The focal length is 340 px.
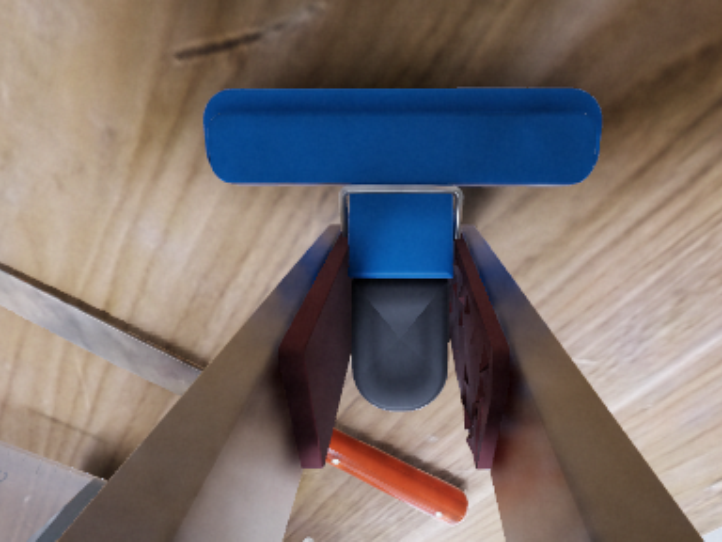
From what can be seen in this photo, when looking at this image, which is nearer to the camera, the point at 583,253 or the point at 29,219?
the point at 583,253

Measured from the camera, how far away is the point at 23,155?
0.105m

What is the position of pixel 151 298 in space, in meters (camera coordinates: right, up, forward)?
(-0.066, -0.009, 0.121)

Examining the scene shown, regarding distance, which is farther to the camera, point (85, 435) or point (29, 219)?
point (85, 435)

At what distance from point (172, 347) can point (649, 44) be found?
0.543 feet

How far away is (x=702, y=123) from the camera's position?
73 millimetres

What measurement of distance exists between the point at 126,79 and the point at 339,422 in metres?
0.126

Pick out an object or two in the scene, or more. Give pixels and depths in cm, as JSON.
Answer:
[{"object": "knife", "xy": [0, 286], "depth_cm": 12.4}]

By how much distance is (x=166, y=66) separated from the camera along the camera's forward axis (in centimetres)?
8.9

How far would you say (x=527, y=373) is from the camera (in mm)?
31

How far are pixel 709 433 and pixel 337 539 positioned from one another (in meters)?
0.178

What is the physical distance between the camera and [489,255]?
57mm

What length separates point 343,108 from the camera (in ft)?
0.224

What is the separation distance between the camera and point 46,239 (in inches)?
4.58

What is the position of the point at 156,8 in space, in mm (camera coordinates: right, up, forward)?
(-44, 59, 84)

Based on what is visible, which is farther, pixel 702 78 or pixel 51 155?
pixel 51 155

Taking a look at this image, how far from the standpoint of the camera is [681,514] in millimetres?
19

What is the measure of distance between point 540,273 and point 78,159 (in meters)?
0.135
